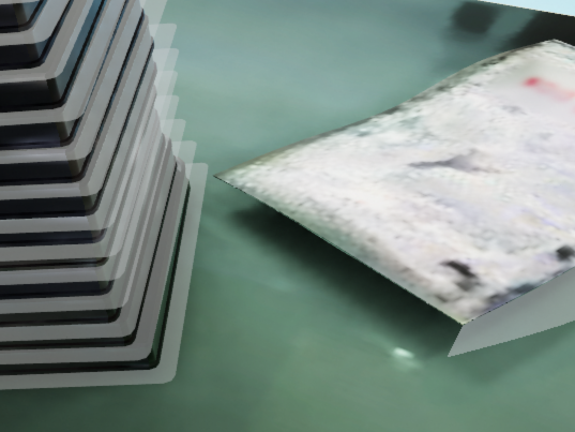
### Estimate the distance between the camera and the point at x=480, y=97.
About 13 inches.

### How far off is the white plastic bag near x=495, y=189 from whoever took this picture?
About 11 inches.

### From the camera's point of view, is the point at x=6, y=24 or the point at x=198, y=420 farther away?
The point at x=198, y=420.

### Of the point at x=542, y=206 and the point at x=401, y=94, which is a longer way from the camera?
The point at x=401, y=94.

